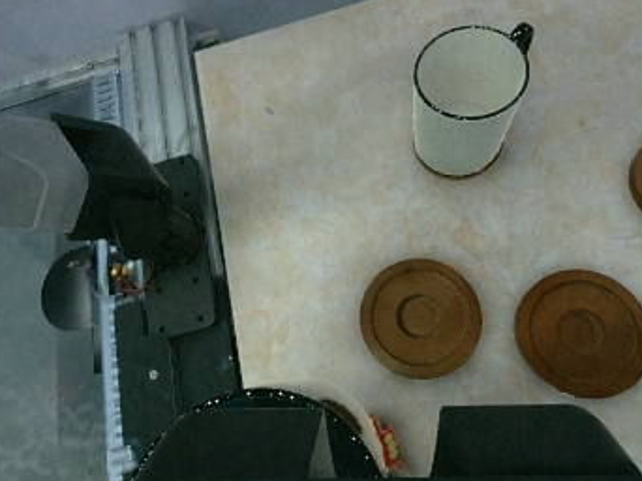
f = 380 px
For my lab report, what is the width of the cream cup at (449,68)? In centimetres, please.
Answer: 8.3
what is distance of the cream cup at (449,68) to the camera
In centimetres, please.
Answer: 34.5
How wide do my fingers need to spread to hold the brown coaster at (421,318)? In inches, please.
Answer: 4.3
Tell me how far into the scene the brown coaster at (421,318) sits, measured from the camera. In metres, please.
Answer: 0.346
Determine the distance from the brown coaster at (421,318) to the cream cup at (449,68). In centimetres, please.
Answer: 23.2
